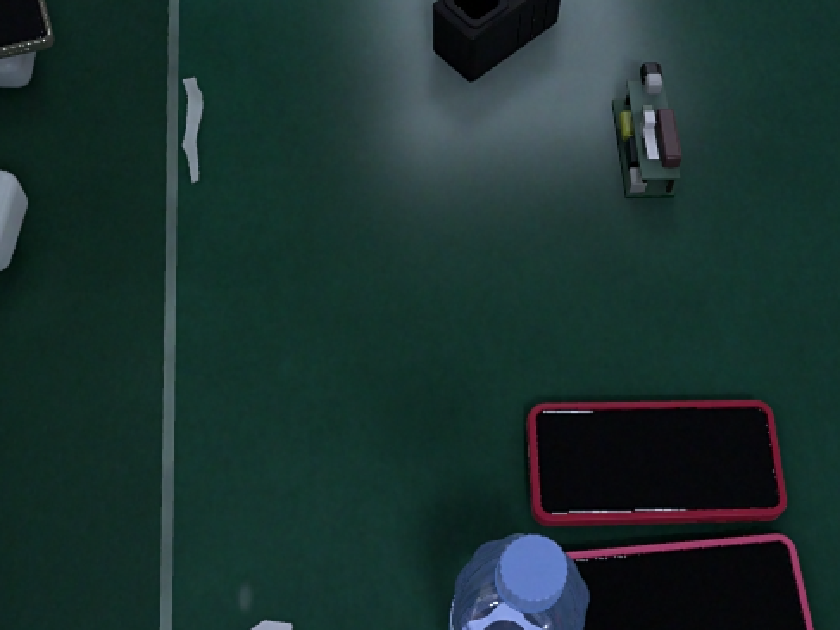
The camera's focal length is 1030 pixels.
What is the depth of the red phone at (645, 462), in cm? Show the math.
True size ≈ 16.7 cm
Edge pixels: (529, 465), (779, 459)
Apparent size = √((779 - 529)² + (465 - 459)²) = 250 px
Distance = focal length · true size / apparent size = 1030 · 16.7 / 250 = 68.8 cm
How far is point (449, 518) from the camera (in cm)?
66.4
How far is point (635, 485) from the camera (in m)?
0.669
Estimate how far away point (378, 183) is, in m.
0.762
